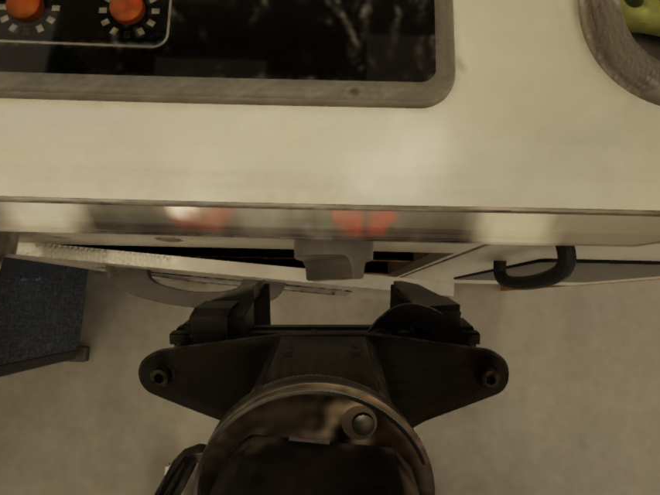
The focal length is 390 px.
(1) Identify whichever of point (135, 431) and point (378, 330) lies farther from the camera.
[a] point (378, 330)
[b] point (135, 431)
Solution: [b]
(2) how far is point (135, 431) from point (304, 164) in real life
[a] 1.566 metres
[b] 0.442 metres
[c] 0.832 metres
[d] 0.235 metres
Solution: [c]
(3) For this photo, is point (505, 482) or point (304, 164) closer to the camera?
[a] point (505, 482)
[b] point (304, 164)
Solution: [b]
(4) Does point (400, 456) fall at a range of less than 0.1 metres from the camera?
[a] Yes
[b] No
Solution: [a]
